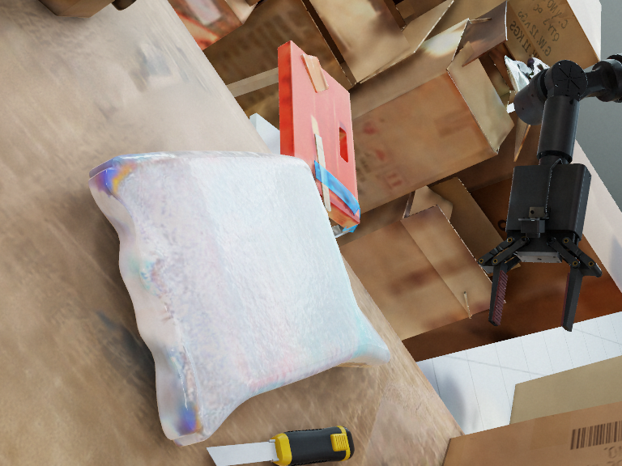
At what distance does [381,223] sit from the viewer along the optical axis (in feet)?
7.502

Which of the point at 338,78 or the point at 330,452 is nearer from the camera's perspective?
the point at 330,452

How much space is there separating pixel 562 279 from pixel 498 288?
4.607ft

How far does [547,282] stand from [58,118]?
75.48 inches

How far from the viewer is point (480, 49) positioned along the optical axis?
6.660 ft

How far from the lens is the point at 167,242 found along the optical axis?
740 millimetres

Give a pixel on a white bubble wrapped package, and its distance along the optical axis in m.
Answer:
(217, 329), 0.739 m

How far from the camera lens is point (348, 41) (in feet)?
7.364

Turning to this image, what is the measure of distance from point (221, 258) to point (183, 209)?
5.6 centimetres

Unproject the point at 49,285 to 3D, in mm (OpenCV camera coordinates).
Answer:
(-217, 44, 706)

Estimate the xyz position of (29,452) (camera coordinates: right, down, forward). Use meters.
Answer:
(-0.210, 0.164, 0.636)

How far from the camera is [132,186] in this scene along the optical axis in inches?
28.86

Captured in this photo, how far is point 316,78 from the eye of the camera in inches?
72.16

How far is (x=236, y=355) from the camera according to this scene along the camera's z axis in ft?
2.442

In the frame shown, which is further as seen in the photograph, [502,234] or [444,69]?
[502,234]

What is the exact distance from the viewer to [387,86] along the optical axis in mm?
2203

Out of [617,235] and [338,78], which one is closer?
[338,78]

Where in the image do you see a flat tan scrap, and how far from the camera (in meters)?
(316, 81), 1.828 meters

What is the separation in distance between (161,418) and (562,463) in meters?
0.514
